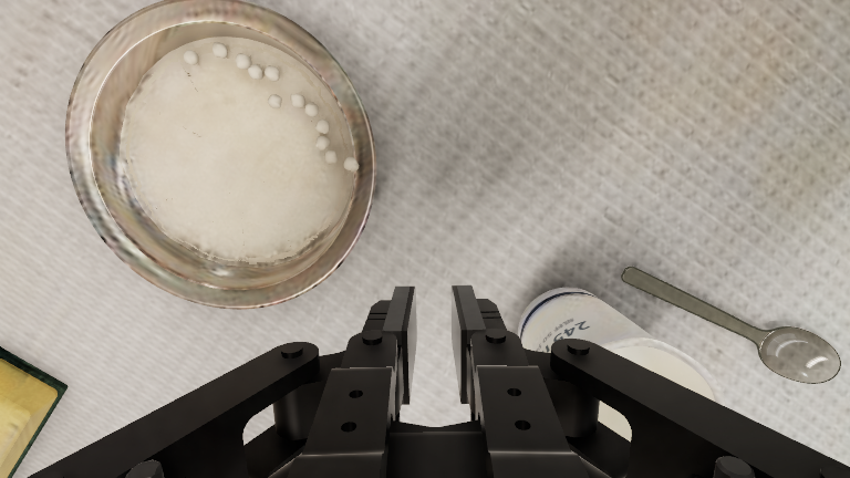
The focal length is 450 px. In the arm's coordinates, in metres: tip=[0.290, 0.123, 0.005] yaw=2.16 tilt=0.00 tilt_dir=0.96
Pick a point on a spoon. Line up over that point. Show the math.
Spoon: pixel (807, 353)
Where the gripper would land: (432, 242)
Gap right in the picture ≈ 0.213 m
Gap up in the picture ≈ -0.069 m
Picture right, in the arm's axes = (cos(yaw), sin(yaw)) = (cos(2.16), sin(2.16)) = (-0.556, 0.831)
Picture up, in the arm's axes = (-sin(yaw), cos(yaw)) = (-0.831, -0.556)
Move = gap right × picture right + gap up × picture up = 0.213 × (-0.556, 0.831) + (-0.069) × (-0.831, -0.556) = (-0.061, 0.215) m
New position = tip + move = (0.290, 0.123) + (-0.061, 0.215) = (0.229, 0.338) m
Distance to move = √((-0.061)² + 0.215²) = 0.223 m
Lined up before moving (within 0.02 m)? 0.223 ≥ 0.02, so no
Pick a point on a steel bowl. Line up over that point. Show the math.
Steel bowl: pixel (152, 41)
Where the gripper would land: (432, 242)
Gap right in the picture ≈ -0.116 m
Gap up in the picture ≈ 0.099 m
Picture right, in the arm's axes = (cos(yaw), sin(yaw)) = (cos(2.16), sin(2.16)) = (-0.556, 0.831)
Picture up, in the arm's axes = (-sin(yaw), cos(yaw)) = (-0.831, -0.556)
Move = gap right × picture right + gap up × picture up = -0.116 × (-0.556, 0.831) + 0.099 × (-0.831, -0.556) = (-0.018, -0.151) m
New position = tip + move = (0.290, 0.123) + (-0.018, -0.151) = (0.272, -0.028) m
Distance to move = √((-0.018)² + (-0.151)²) = 0.152 m
Lined up before moving (within 0.02 m)? 0.152 ≥ 0.02, so no
